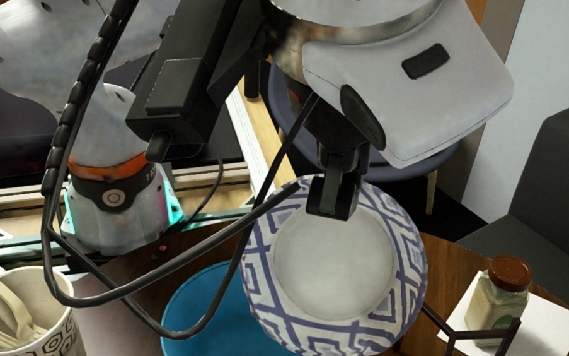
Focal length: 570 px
### How far does the camera sit from the wire stand near x=471, y=335 (centimetres)? Format: JSON
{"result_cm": 53.7}

### How far does the camera sit from the spot at pixel x=321, y=98 (centimetres)? Format: JSON
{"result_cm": 29.3}

### How far does the camera sit from the plastic utensil near x=6, y=343 (centimetres)? Format: JSON
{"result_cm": 49.7}

### How far does the camera sit from the spot at pixel x=43, y=238 (centimetres)? Format: JSON
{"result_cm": 30.6}

### How far does the camera sit from the spot at pixel x=94, y=340 (centimetres)? Format: JSON
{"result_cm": 62.9}

### How far does the camera sit from the spot at pixel x=25, y=55 (centimetres)? Format: JSON
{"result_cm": 60.5}

### Which is more close to camera, the spot at pixel x=248, y=39 or the spot at pixel x=542, y=227? Format: JSON
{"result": "spot at pixel x=248, y=39"}

